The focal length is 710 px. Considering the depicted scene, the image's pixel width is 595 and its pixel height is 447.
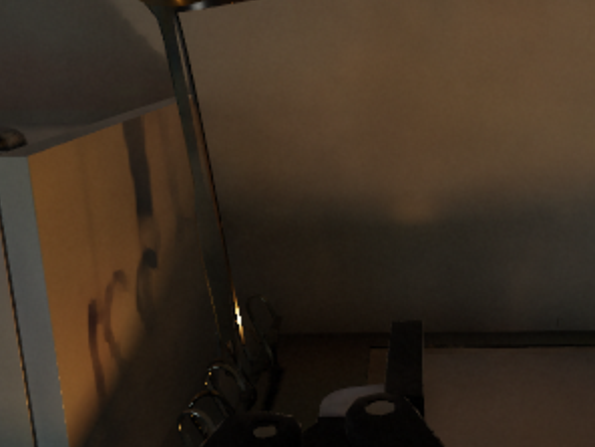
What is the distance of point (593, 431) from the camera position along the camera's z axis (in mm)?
553

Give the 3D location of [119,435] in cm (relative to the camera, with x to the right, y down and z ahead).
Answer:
(-12.4, 15.2, 54.3)

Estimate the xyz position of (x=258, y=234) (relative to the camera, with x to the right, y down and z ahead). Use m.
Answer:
(-0.038, 0.011, 0.763)

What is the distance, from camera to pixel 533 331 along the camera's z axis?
0.747 meters

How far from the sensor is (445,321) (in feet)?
2.492

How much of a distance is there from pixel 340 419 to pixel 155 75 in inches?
25.54

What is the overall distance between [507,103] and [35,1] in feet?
1.525

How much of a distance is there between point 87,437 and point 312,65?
1.287 feet

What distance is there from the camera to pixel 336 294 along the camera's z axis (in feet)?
2.523

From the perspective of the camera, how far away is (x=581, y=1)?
649 mm

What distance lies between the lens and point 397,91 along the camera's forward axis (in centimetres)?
70.0

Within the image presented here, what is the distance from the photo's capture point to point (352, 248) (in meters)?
0.752

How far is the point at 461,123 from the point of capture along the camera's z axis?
0.699 meters

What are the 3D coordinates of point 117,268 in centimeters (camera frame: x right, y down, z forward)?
(-12.5, 3.2, 54.0)

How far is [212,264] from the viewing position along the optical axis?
0.500 metres

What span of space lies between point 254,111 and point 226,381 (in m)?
0.301

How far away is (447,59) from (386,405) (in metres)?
0.612
